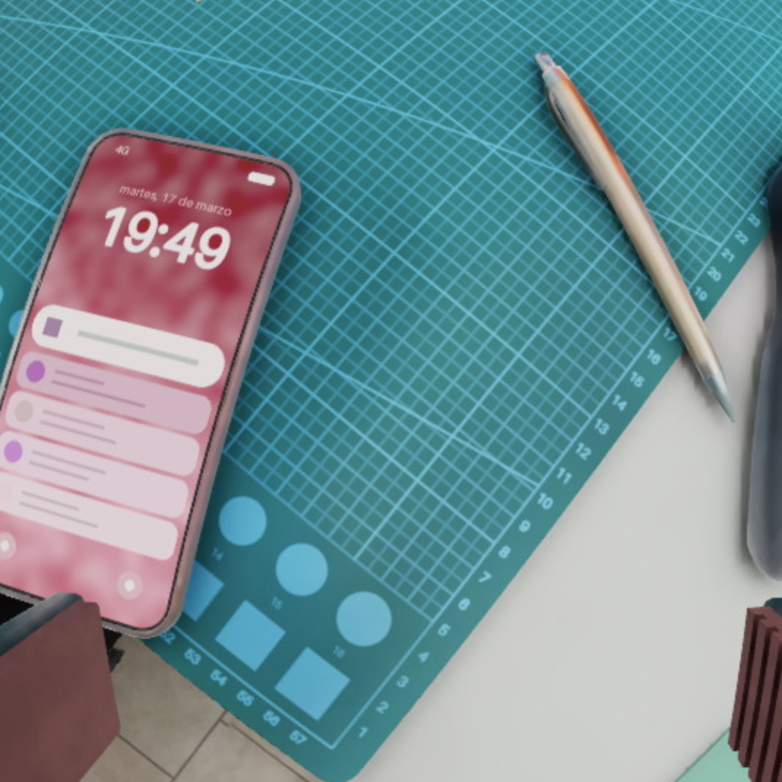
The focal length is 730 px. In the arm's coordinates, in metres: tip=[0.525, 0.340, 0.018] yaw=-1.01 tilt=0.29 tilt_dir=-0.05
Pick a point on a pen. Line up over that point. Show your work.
Pen: at (595, 146)
Where the gripper would land: (380, 572)
Offset right in the picture ~ 0.068 m
Offset up in the picture ~ 0.139 m
Picture right, in the arm's axes = (cos(yaw), sin(yaw)) = (cos(-1.01), sin(-1.01)) = (0.532, -0.847)
Picture up, in the arm's axes = (-sin(yaw), cos(yaw)) = (0.847, 0.532)
Move = offset right * picture right + offset up * picture up = 0.068 * (0.532, -0.847) + 0.139 * (0.847, 0.532) = (0.154, 0.016) m
New position = tip + move = (0.525, 0.340) + (0.154, 0.016) = (0.679, 0.356) m
Length of the move = sqrt(0.154**2 + 0.016**2) = 0.155 m
Lined up to begin with (within 0.02 m)? 0.155 >= 0.02, so no
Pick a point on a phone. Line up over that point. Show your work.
Phone: at (101, 411)
Where the gripper would land: (380, 572)
Offset right in the picture ~ -0.083 m
Offset up in the picture ~ 0.046 m
Picture right, in the arm's axes = (cos(yaw), sin(yaw)) = (cos(-1.01), sin(-1.01)) = (0.532, -0.847)
Picture up, in the arm's axes = (-sin(yaw), cos(yaw)) = (0.847, 0.532)
Move = offset right * picture right + offset up * picture up = -0.083 * (0.532, -0.847) + 0.046 * (0.847, 0.532) = (-0.005, 0.095) m
New position = tip + move = (0.525, 0.340) + (-0.005, 0.095) = (0.520, 0.435) m
Length of the move = sqrt((-0.005)**2 + 0.095**2) = 0.095 m
Lined up to begin with (within 0.02 m)? 0.095 >= 0.02, so no
